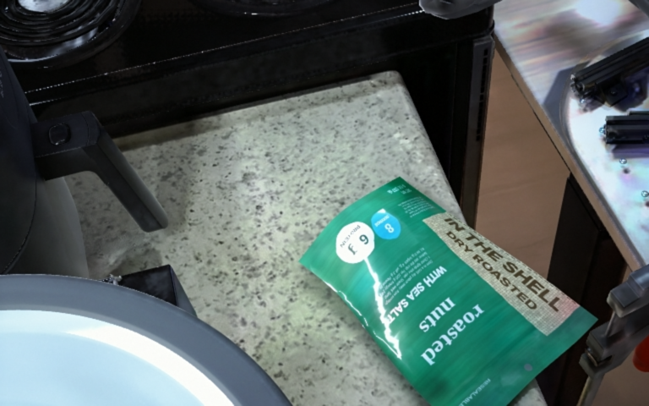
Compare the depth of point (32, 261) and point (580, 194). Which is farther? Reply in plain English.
It would be point (580, 194).
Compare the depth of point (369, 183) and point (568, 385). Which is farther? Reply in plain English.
It would be point (568, 385).
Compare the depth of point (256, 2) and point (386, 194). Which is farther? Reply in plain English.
It would be point (256, 2).
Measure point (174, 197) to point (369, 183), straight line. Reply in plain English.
Around 171 millimetres.
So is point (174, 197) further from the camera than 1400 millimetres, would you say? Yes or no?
No.
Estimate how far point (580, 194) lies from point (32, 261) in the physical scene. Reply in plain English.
Approximately 633 millimetres.
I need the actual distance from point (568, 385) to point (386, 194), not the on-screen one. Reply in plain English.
I get 663 millimetres.
